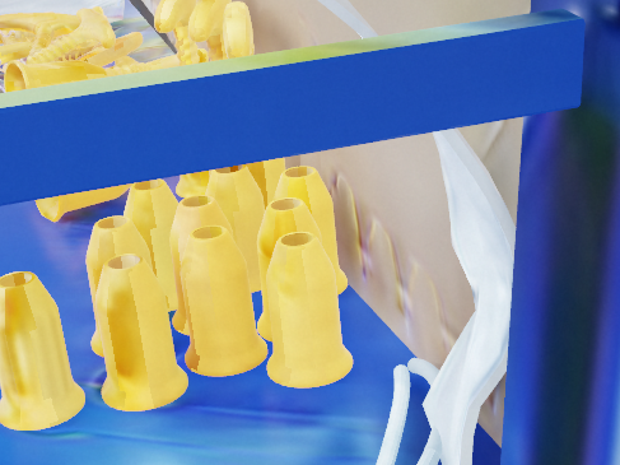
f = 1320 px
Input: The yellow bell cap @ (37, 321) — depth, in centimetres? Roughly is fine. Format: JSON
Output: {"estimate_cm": 48}
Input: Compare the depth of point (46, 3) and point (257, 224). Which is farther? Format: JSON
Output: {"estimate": "point (46, 3)"}
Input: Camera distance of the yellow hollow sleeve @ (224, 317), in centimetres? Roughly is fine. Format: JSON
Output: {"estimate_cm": 51}
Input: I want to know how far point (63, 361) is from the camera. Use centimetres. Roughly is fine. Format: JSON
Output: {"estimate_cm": 50}
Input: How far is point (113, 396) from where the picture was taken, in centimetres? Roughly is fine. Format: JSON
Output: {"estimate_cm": 50}
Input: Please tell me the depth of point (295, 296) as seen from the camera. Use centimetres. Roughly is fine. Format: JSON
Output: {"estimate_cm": 49}
